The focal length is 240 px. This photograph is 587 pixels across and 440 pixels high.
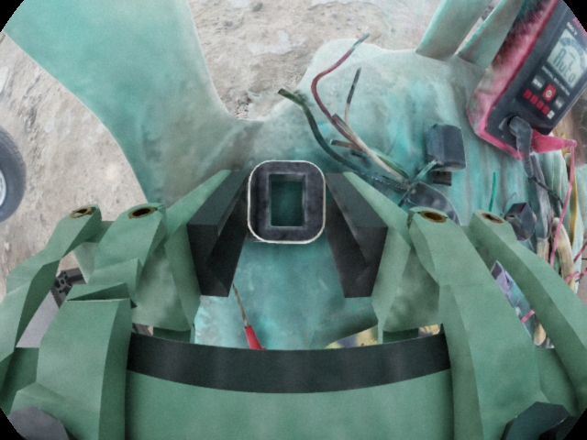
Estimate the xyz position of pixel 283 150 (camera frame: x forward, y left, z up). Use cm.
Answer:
(11.7, 0.5, 3.5)

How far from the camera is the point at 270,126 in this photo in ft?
0.38

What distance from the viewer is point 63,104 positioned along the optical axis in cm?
50.6

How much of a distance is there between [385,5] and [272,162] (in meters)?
0.98

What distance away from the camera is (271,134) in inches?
4.58

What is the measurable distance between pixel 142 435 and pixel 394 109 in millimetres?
153

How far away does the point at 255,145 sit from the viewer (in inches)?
4.58

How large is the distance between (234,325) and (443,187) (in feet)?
0.46

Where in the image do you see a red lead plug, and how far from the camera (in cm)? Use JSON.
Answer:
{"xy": [537, 145], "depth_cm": 8.8}

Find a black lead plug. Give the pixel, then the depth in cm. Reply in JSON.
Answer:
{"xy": [521, 129], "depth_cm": 8.7}

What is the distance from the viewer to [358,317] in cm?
11.7

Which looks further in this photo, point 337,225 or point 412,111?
point 412,111

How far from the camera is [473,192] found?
0.12m

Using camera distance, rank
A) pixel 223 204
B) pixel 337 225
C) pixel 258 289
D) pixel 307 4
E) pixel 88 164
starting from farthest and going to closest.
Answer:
pixel 307 4 → pixel 88 164 → pixel 258 289 → pixel 337 225 → pixel 223 204

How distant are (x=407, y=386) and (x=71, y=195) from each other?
87.0 cm

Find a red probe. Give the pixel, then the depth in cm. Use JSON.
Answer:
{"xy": [248, 330], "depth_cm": 10.7}

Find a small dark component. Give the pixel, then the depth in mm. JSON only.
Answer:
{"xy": [441, 138], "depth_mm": 106}

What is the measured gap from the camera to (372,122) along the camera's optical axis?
0.389 ft

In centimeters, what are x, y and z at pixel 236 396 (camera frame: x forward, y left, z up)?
(1.7, 0.5, -1.6)

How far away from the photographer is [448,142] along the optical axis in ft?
0.35

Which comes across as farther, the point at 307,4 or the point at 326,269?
the point at 307,4
